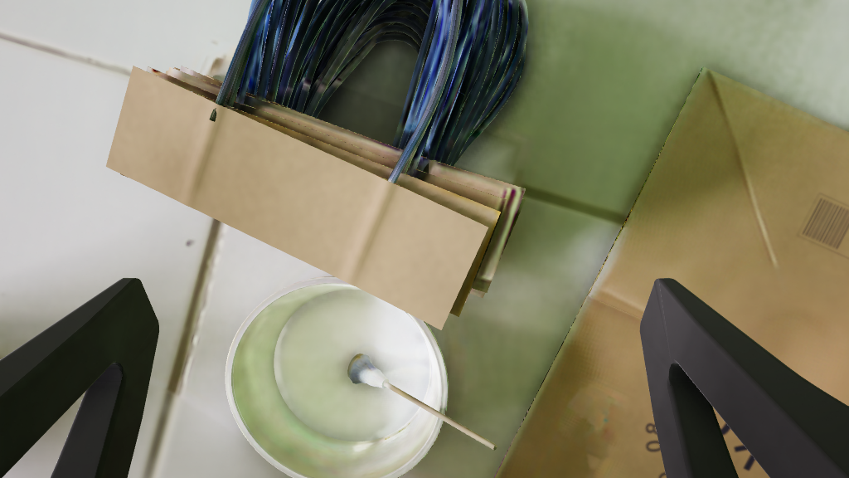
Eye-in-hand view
[request] width check, the cardboard strip near (272, 167) vs 0.09 meters: is it wider
[reply] no
[request] Kindly provide the distance between the cardboard strip near (272, 167) and the glue swab near (363, 367).
[reply] around 0.127 meters
[request] Say the depth of the cardboard strip near (272, 167).
[reply] around 0.256 meters
[request] What's the camera's distance to the glue swab?
[reply] around 0.333 meters
